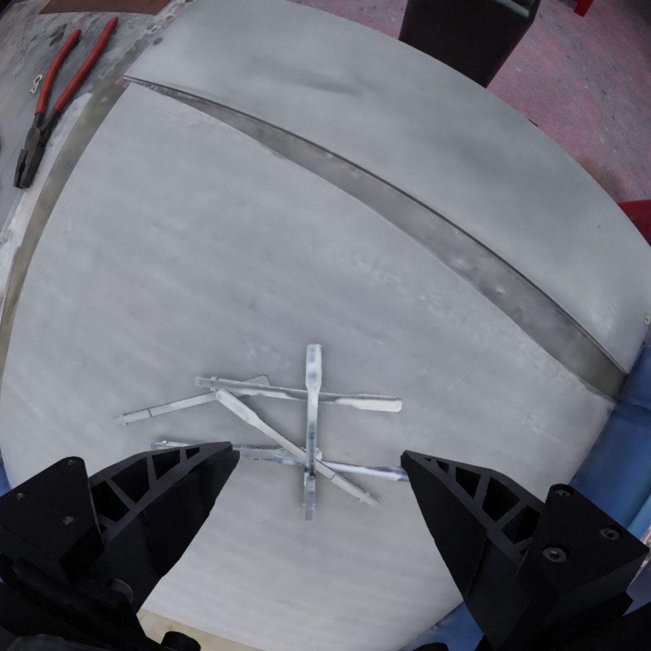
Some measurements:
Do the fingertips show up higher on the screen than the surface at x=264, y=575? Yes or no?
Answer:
Yes.
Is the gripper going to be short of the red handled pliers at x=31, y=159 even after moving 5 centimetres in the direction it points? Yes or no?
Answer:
No.
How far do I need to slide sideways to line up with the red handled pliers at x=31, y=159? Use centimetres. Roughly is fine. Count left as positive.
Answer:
+21
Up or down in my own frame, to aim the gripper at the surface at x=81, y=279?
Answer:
up
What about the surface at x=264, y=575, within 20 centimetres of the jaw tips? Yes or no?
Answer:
Yes.
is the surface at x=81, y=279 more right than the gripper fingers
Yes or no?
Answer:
No.
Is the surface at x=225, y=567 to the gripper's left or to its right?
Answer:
left
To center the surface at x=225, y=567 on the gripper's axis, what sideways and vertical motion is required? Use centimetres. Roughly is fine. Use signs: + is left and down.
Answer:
+7, +11
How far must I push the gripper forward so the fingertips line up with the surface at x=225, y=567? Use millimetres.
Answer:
39
